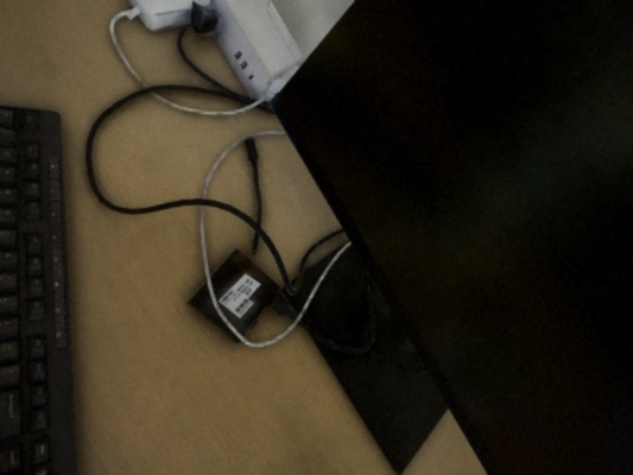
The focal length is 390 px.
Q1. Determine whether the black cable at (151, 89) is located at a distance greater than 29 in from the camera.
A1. no

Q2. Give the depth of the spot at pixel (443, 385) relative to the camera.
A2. 15.2 in

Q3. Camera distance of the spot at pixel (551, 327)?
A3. 11.0 in

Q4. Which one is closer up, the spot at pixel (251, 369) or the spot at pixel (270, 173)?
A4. the spot at pixel (251, 369)

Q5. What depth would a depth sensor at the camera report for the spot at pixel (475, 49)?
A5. 9.2 in

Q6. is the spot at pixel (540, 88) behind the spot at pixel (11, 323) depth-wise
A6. no

